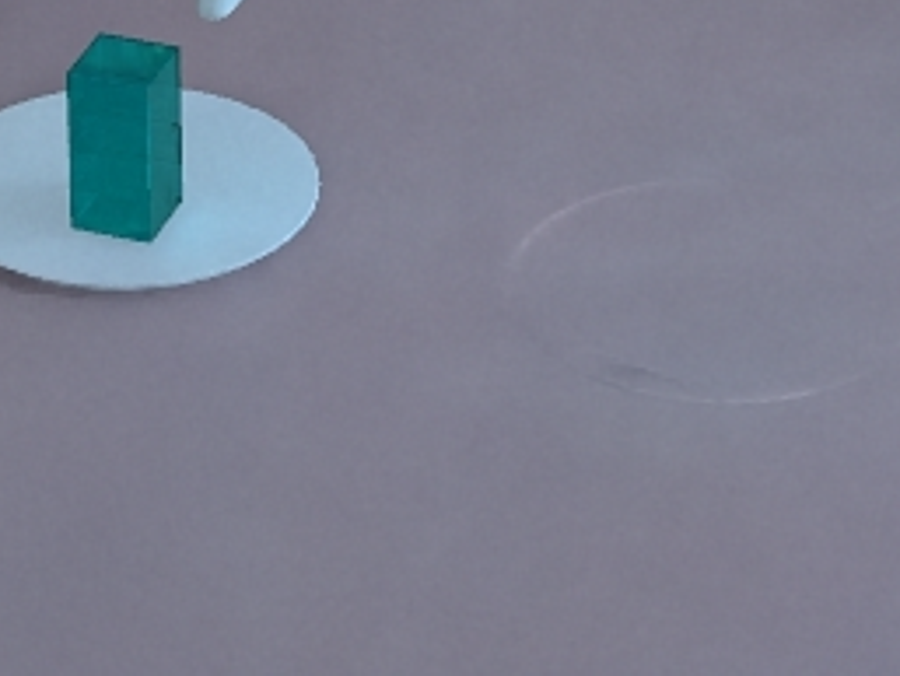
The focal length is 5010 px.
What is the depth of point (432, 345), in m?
1.091
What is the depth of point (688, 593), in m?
1.010
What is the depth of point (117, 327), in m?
1.098
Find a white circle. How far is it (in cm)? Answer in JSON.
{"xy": [246, 162], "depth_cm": 115.4}
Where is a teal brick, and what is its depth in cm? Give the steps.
Location: (138, 82)
Edges: (124, 38), (124, 238)
Size in pixels = 238 − 38 = 200 px
Actual size ≈ 4.5 cm
Distance from the camera = focal length × actual size ÷ size in pixels = 5010 × 4.5 ÷ 200 = 112.7 cm
